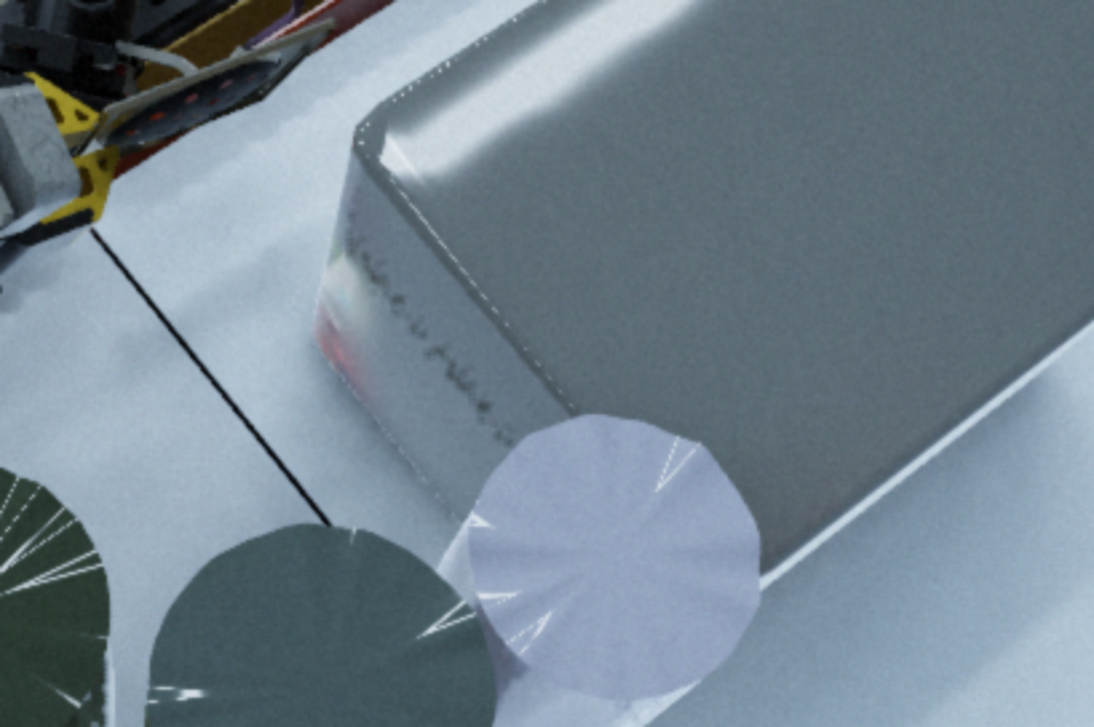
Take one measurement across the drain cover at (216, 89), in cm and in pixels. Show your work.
Actual span ≈ 10.4 cm
Edges: (75, 147), (312, 51)
Apparent span = sqrt((312 - 75)^2 + (147 - 51)^2) = 256 px
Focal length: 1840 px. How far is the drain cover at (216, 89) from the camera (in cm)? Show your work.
Distance from the camera = focal length * actual span / apparent span = 1840 * 10.4 / 256 = 74.8 cm
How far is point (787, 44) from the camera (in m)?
0.671
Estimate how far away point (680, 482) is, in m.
0.551
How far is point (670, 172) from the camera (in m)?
0.651
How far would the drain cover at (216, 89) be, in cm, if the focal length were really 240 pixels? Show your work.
Distance from the camera = focal length * actual span / apparent span = 240 * 10.4 / 256 = 9.8 cm
